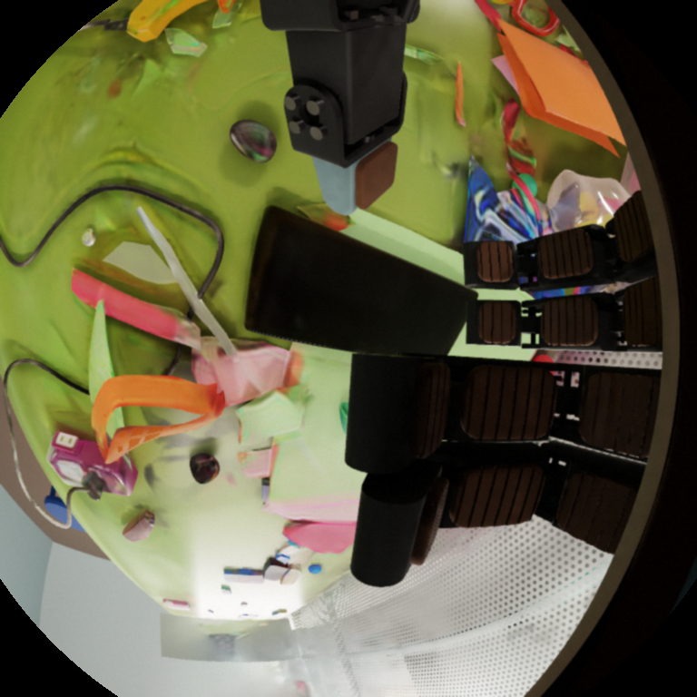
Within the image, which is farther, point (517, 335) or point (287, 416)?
point (287, 416)

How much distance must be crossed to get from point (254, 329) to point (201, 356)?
50 mm

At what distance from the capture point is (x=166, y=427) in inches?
7.03

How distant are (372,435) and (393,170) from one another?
79mm

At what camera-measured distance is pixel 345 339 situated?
0.683 feet

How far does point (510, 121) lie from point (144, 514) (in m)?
0.584

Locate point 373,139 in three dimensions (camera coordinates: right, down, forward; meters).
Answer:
(0.007, -0.058, 0.065)

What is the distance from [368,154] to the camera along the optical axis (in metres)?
0.067

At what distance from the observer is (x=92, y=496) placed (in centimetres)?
18.3

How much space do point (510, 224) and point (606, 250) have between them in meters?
0.134

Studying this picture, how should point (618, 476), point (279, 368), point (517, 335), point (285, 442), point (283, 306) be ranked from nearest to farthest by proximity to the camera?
point (618, 476) < point (517, 335) < point (283, 306) < point (279, 368) < point (285, 442)

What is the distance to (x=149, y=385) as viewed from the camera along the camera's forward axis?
0.506ft

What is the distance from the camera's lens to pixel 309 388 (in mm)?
230

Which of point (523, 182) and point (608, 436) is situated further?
point (523, 182)

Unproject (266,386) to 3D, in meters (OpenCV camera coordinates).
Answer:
(-0.064, 0.029, 0.216)

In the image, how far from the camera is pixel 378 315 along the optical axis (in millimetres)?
203

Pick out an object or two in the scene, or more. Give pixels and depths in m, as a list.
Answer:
- black phone [389,296]: 0.198 m
- glue gun cable [150,194]: 0.127 m
- glue stick [187,289]: 0.165 m
- orange paper sheet [558,103]: 0.111 m
- red twisted strip [521,162]: 0.168 m

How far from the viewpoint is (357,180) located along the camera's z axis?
7.1cm
